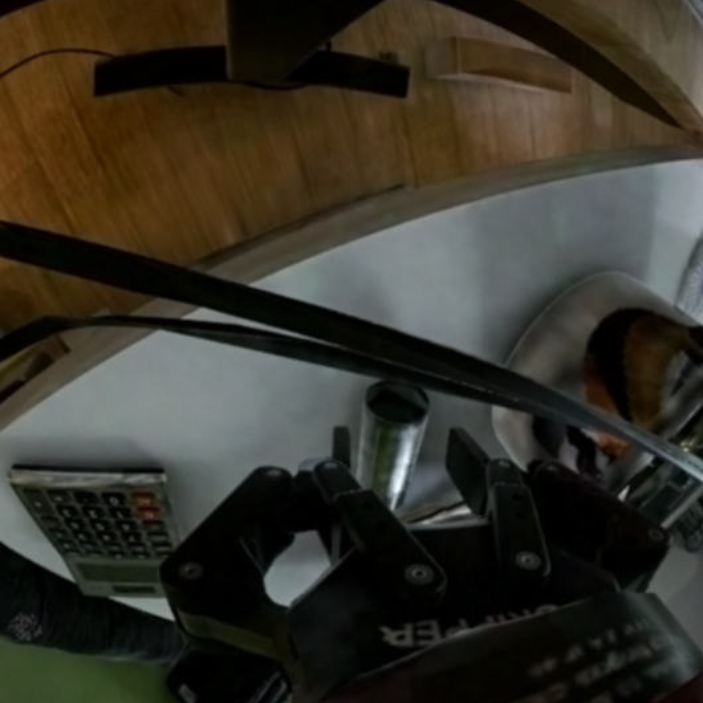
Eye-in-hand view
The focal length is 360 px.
From the viewpoint of this photo, the round coaster @ <694, 289> is 9 inches away.
The range from the camera to the brown carton @ <458, 63> is 22 inches.
The distance between the camera and point <8, 495> comes out to 6 inches.
In this image, the depth of point <580, 491> is roughly 4 inches.
When the silver calculator @ <121, 549> and point <102, 328> are compared by camera distance, the farther is point <102, 328>.
Ranking point <434, 5> and point <451, 520> by depth, the farther comes out as point <434, 5>.
When point <141, 227> and point <415, 215> are compared by camera distance, the farther is point <141, 227>.
